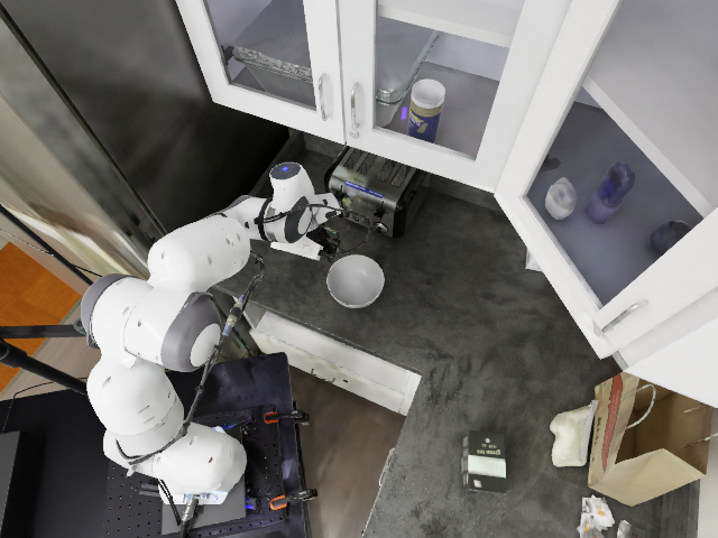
[request] Depth to the surface at 186,38, please.
A: 145.8 cm
B: 219.9 cm
C: 96.6 cm
D: 64.0 cm
[reply] C
[request] Depth to the black box near 490,473, please.
A: 101.1 cm
B: 30.6 cm
C: 55.6 cm
D: 183.7 cm
[reply] A
[request] Depth to the white bowl near 364,279, please.
A: 34.1 cm
B: 271.5 cm
C: 136.0 cm
D: 68.1 cm
[reply] C
[request] Depth to the packet near 601,506, please.
A: 103.6 cm
B: 163.1 cm
[reply] A
